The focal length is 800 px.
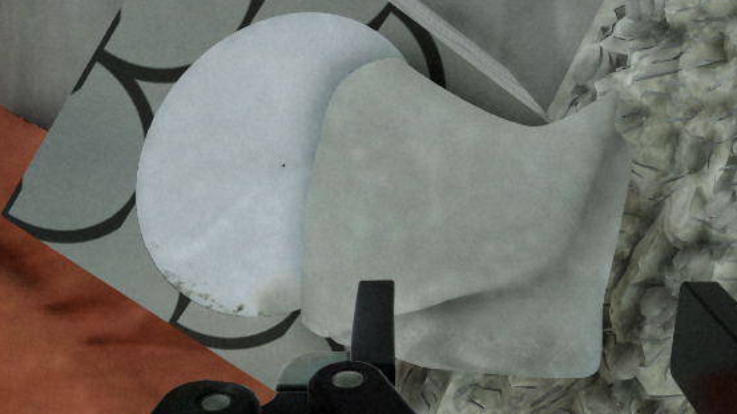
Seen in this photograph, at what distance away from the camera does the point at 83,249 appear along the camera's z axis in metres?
0.224

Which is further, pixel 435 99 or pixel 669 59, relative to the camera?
pixel 669 59

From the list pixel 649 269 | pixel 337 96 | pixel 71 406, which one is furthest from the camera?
pixel 71 406

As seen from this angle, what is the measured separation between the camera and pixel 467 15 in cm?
31.8

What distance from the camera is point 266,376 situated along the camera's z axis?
234 millimetres

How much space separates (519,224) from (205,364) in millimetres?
213

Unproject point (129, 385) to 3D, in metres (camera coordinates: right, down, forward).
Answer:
(-0.105, 0.079, 0.354)

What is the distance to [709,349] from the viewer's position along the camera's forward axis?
14.4 cm

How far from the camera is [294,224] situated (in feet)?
0.741

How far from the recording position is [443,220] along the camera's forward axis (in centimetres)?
19.3

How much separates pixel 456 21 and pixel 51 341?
0.717 feet

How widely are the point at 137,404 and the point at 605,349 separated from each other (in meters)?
0.212

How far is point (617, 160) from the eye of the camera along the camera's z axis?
0.184 metres

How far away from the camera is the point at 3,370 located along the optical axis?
1.132ft

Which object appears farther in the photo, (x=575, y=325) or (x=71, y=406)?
(x=71, y=406)

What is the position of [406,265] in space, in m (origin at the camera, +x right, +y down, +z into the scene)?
(0.009, 0.015, 0.200)

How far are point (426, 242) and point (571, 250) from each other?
0.115 feet
